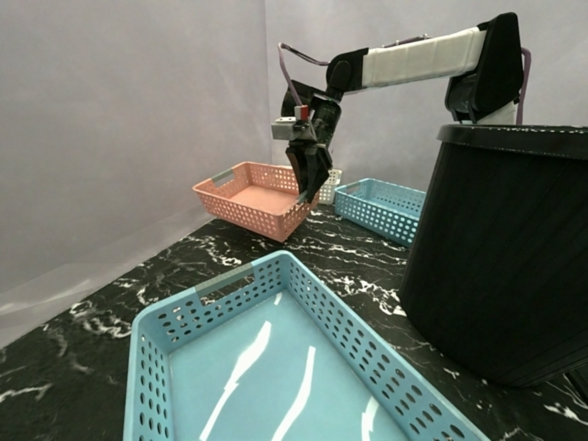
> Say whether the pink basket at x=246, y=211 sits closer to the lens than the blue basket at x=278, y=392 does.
Nope.
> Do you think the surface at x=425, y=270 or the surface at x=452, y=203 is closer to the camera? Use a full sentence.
For the surface at x=425, y=270 versus the surface at x=452, y=203, closer to the camera is the surface at x=452, y=203.
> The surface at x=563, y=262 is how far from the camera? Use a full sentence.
The range from the camera to the surface at x=563, y=262 is 136 mm.
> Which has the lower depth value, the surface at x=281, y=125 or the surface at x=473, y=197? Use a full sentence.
Looking at the surface at x=281, y=125 and the surface at x=473, y=197, the camera sits closer to the surface at x=473, y=197.
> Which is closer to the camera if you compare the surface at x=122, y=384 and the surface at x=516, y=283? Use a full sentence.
Between the surface at x=122, y=384 and the surface at x=516, y=283, the one closer to the camera is the surface at x=516, y=283.
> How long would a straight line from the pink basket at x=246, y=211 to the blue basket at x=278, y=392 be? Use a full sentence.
A straight line from the pink basket at x=246, y=211 to the blue basket at x=278, y=392 would be 299 mm long.
